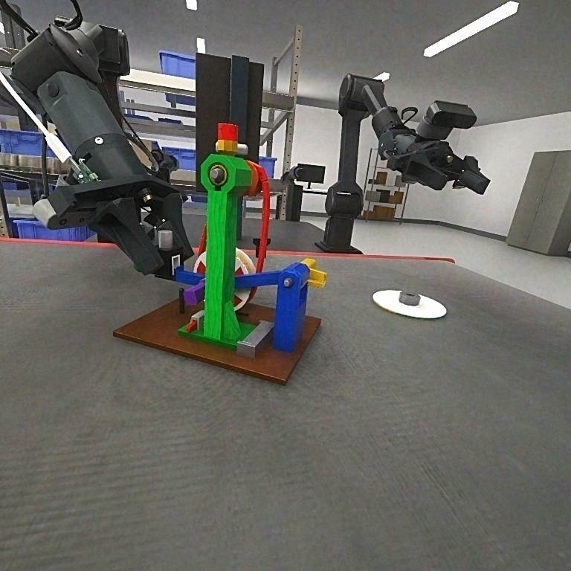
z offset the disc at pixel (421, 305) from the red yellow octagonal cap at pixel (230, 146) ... 20 centimetres
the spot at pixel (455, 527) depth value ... 16 centimetres
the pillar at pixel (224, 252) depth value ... 28 centimetres
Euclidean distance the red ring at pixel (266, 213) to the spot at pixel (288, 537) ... 25 centimetres
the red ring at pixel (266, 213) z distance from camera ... 31 centimetres
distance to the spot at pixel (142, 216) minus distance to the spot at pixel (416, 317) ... 78 centimetres
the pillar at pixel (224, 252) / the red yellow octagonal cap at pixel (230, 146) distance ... 9 centimetres
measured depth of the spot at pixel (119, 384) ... 25 centimetres
